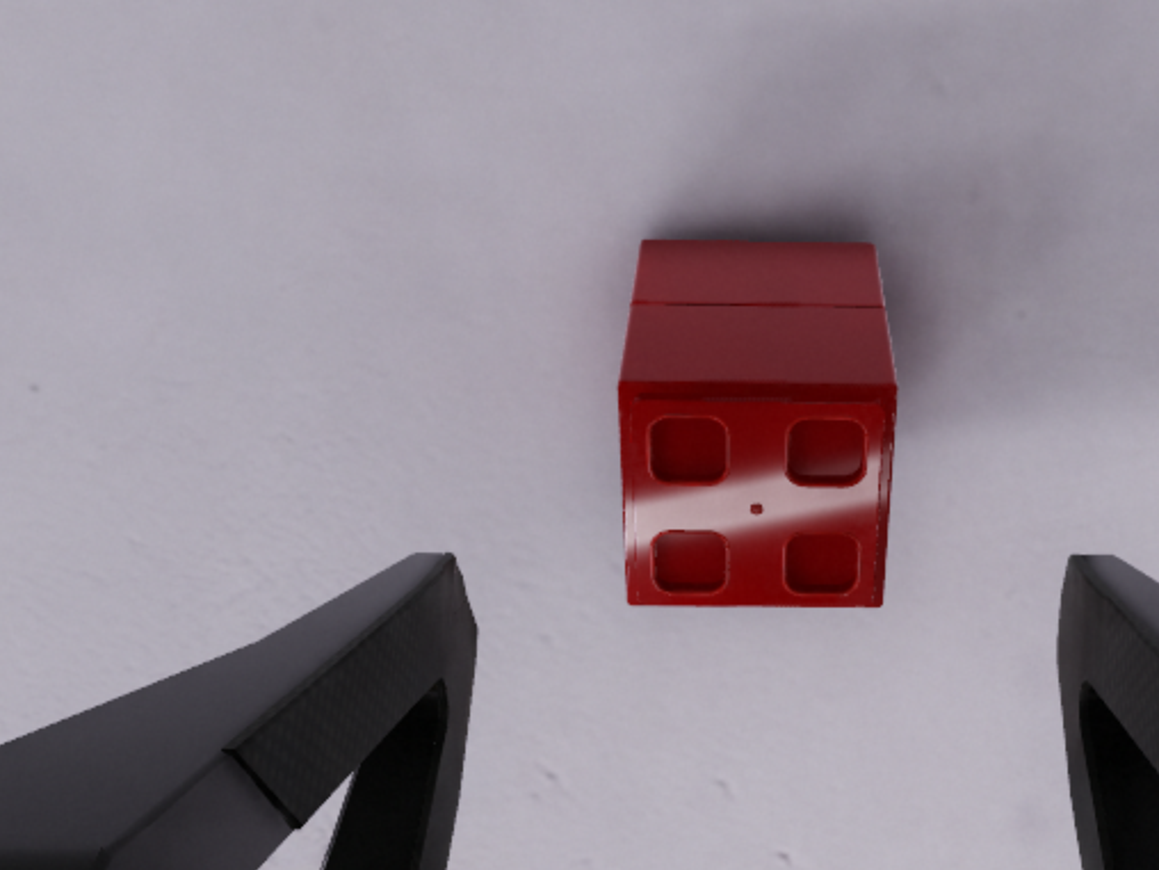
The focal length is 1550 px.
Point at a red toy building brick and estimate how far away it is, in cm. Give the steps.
Location: (758, 455)
Edge pixels: (758, 306), (758, 607)
Span in the image = 607 - 306 = 301 px
Actual span ≈ 3.6 cm
Depth = focal length * actual span / span in the image = 1550 * 3.6 / 301 = 18.5 cm
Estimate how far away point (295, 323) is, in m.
0.209
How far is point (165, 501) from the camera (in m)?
0.224
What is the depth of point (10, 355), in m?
0.211
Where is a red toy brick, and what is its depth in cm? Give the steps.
Location: (706, 279)
Edge pixels: (634, 272), (880, 275)
Span in the image = sqrt((880 - 634)^2 + (275 - 272)^2) = 246 px
Actual span ≈ 3.1 cm
Depth = focal length * actual span / span in the image = 1550 * 3.1 / 246 = 19.5 cm
